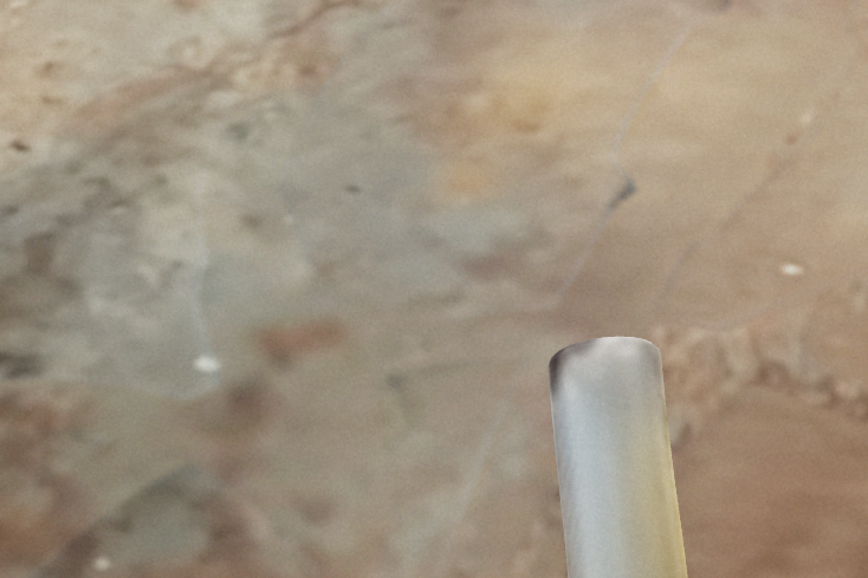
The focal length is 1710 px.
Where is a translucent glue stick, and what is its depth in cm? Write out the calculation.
Location: (606, 517)
Edge pixels: (566, 562), (684, 552)
Apparent span = sqrt((684 - 566)^2 + (562 - 552)^2) = 118 px
Real span ≈ 1.2 cm
Distance from the camera = focal length * real span / apparent span = 1710 * 1.2 / 118 = 17.4 cm
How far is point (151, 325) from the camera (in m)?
0.254
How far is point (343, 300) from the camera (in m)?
0.256
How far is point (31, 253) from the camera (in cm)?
25.8
